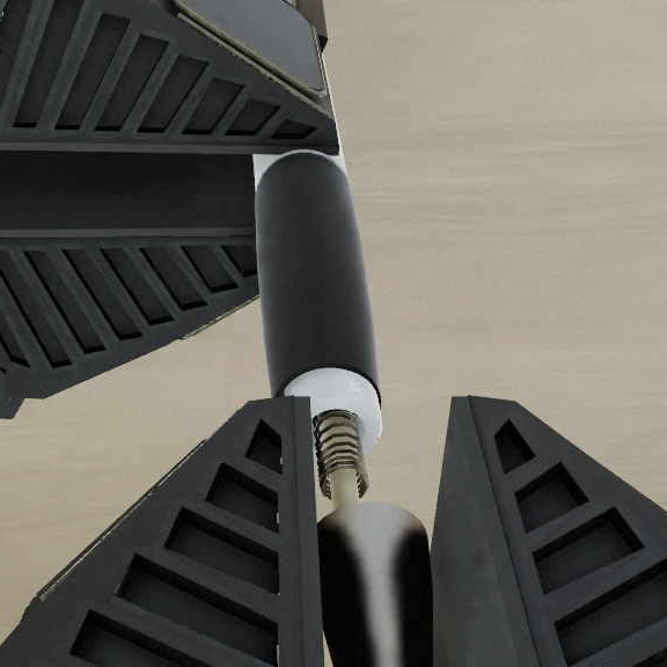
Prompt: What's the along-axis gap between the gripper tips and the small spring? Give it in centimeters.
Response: 0.9 centimeters

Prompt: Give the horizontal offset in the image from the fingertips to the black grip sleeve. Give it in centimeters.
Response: left 0.4 centimeters

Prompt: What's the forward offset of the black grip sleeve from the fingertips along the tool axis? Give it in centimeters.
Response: 4.2 centimeters

